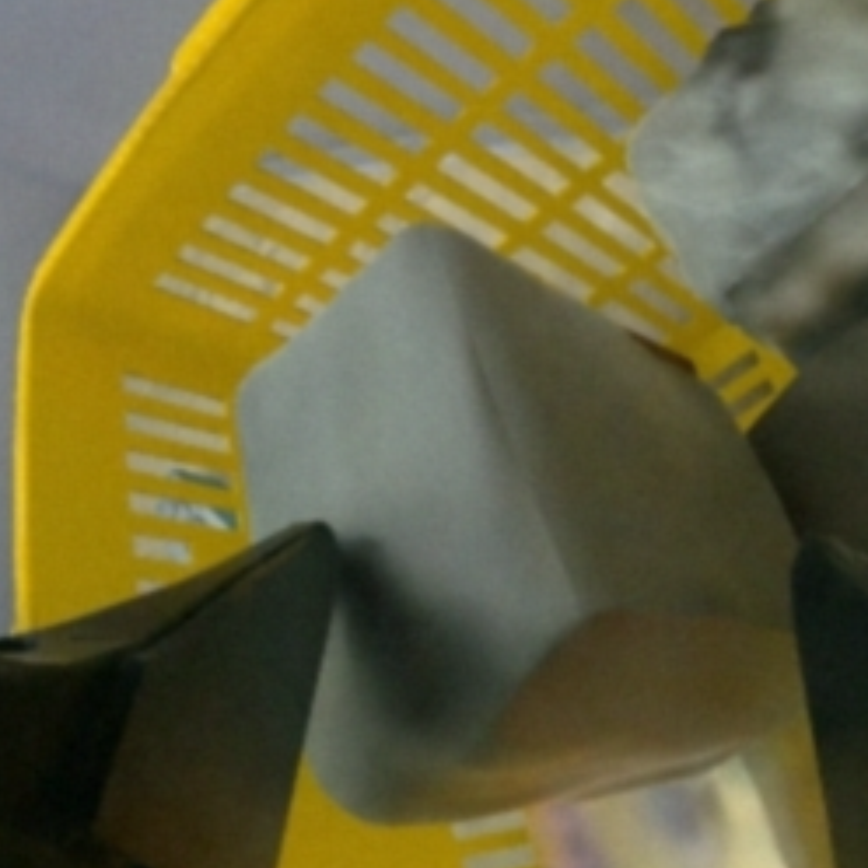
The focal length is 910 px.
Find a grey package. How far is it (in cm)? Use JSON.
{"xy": [453, 488], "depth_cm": 14.3}
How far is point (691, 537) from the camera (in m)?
0.166
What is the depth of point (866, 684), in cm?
11.1
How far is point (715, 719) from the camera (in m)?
0.183
